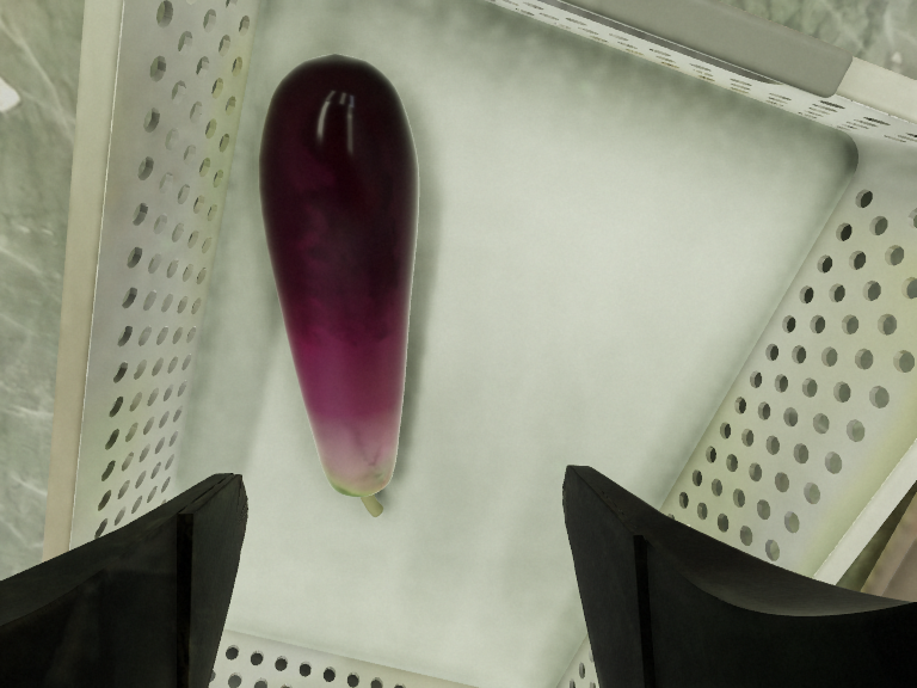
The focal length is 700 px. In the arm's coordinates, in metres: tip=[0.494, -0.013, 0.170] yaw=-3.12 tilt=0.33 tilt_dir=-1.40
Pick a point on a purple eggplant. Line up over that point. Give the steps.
Purple eggplant: pixel (358, 293)
Where the gripper would land: (427, 272)
Error right in the image ≈ -0.018 m
Error up in the image ≈ 0.007 m (as if seen from straight overhead; perspective puts the point's pixel below the landing spot)
Image right, in the arm's axes = (cos(yaw), sin(yaw)) = (cos(-3.12), sin(-3.12)) = (-1.000, -0.022)
Image up, in the arm's axes = (-sin(yaw), cos(yaw)) = (0.022, -1.000)
Move = error right × image right + error up × image up = -0.018 × (-1.000, -0.022) + 0.007 × (0.022, -1.000) = (0.018, -0.007) m
New position = tip + move = (0.494, -0.013) + (0.018, -0.007) = (0.512, -0.020) m
Length of the move = √(0.018² + (-0.007)²) = 0.019 m
Lined up before moving (within 0.02 m)? 0.019 < 0.02, so yes
